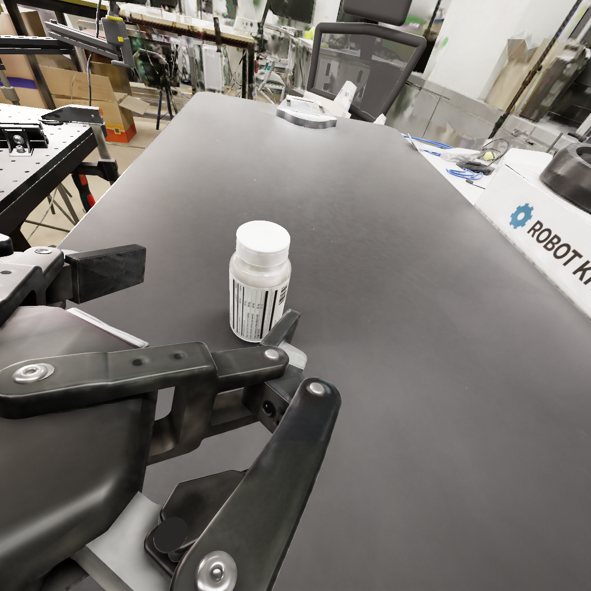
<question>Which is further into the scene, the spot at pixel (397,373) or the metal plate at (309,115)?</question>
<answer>The metal plate at (309,115).</answer>
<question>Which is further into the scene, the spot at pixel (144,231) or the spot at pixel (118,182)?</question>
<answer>The spot at pixel (118,182).</answer>
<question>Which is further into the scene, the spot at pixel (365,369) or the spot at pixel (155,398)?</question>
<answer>The spot at pixel (365,369).</answer>
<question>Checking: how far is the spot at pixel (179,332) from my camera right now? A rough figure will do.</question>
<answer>25 cm.</answer>
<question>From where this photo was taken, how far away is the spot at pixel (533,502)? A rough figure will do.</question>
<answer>20 cm.</answer>
